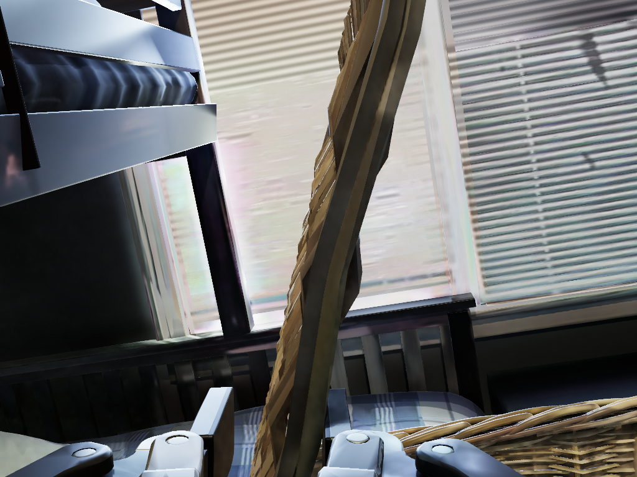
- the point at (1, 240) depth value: 189.2 centimetres
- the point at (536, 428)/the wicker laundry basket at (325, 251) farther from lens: The point at (536, 428)
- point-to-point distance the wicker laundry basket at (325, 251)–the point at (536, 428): 44.6 centimetres
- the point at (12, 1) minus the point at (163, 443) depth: 63.9 centimetres
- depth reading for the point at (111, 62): 114.2 centimetres
